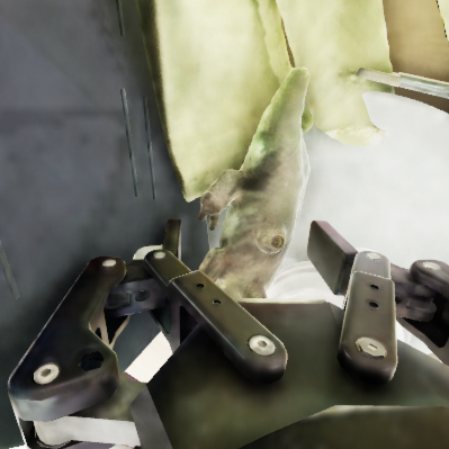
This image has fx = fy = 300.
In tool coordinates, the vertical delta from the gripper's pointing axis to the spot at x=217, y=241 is 32 millimetres down.
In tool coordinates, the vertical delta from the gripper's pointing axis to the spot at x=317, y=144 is 44 millimetres up.
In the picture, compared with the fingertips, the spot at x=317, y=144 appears higher.
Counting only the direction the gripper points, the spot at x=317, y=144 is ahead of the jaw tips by 13 millimetres.
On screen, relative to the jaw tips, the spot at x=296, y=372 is lower.
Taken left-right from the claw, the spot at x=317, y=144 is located 39 millimetres right.
